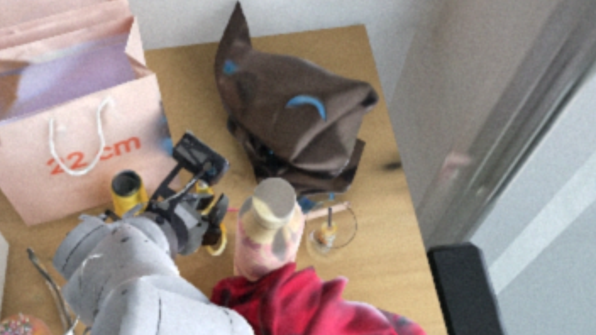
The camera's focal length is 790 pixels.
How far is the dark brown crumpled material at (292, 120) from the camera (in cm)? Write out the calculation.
Real span ≈ 24.9 cm
Endpoints: (213, 70), (358, 161)
Span in the image = √((358 - 213)² + (161 - 70)²) = 171 px
Distance = focal length × real span / span in the image = 790 × 24.9 / 171 = 115.0 cm
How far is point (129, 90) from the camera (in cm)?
94.7
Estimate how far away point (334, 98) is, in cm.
112.0
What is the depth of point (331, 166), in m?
1.083
